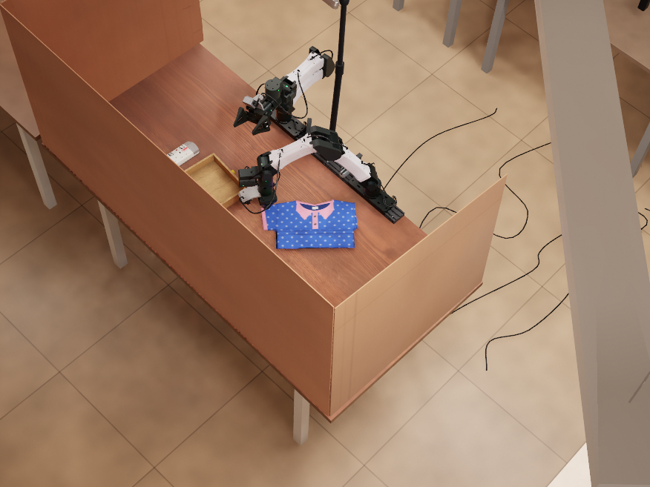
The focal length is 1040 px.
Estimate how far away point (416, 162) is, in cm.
510.1
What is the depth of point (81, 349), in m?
4.44
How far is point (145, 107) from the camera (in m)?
4.22
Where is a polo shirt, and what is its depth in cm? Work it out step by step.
Position in the image: (332, 224)
Endpoints: (262, 224), (357, 223)
Apparent size = sqrt((357 - 262)**2 + (224 - 223)**2) = 95 px
Actual size ~ 36.2 cm
Distance = focal length * actual size / apparent size = 1040 * 36.2 / 95 = 396.3 cm
